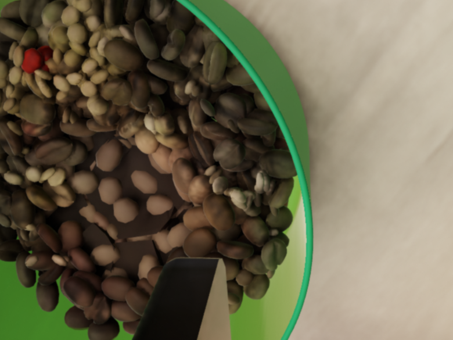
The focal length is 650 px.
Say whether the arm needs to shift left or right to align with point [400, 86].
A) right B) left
A
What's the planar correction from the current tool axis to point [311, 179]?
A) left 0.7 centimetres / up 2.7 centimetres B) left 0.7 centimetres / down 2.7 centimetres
B
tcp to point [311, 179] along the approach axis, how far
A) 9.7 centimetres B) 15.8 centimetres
A
